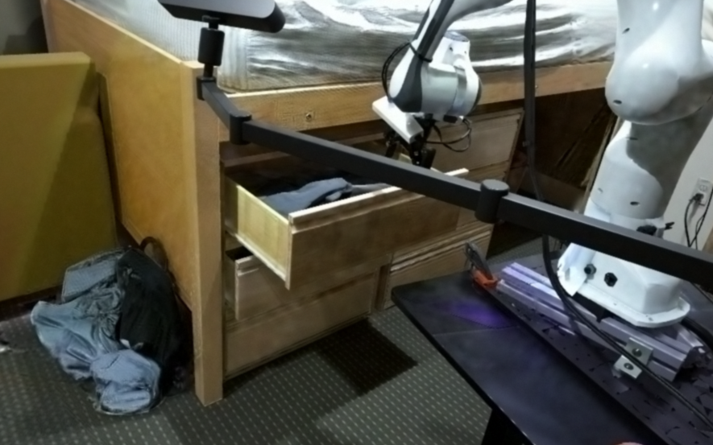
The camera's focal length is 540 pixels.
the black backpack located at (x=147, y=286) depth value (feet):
5.3
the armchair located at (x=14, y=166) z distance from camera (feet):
5.4
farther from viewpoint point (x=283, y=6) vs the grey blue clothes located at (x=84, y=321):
grey blue clothes located at (x=84, y=321)
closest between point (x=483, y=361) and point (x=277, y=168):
point (x=483, y=361)
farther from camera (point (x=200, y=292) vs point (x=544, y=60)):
point (x=544, y=60)
